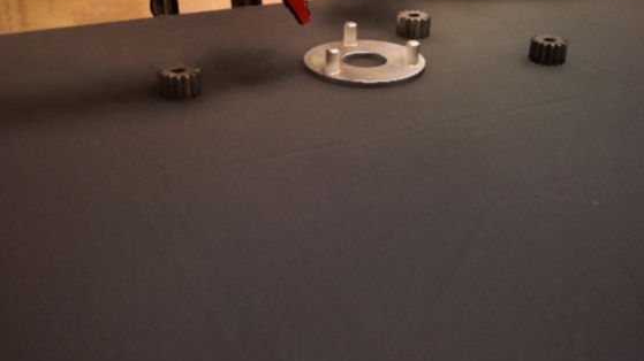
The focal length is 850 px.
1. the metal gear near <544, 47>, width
4.2 centimetres.
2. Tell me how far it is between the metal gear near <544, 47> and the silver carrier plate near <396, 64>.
17.3 centimetres.
